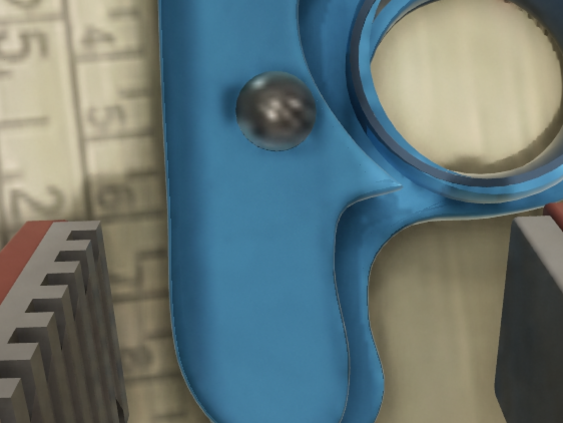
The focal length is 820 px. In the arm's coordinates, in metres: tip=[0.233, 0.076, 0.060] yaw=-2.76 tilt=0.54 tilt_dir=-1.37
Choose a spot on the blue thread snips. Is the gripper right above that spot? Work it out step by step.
Blue thread snips: pixel (278, 0)
Where the gripper would land: (291, 316)
Error right in the picture ≈ 0.000 m
Error up in the picture ≈ 0.035 m
Picture right, in the arm's axes = (cos(yaw), sin(yaw)) = (cos(-2.76), sin(-2.76)) = (-0.928, -0.372)
Picture up, in the arm's axes = (-sin(yaw), cos(yaw)) = (0.372, -0.928)
Move = error right * picture right + error up * picture up = 0.000 * (-0.928, -0.372) + 0.035 * (0.372, -0.928) = (0.013, -0.032) m
New position = tip + move = (0.233, 0.076) + (0.013, -0.032) = (0.246, 0.044) m
Distance to move = sqrt(0.013^2 + (-0.032)^2) = 0.035 m
Lined up (within 0.02 m)? 0.035 >= 0.02, so no
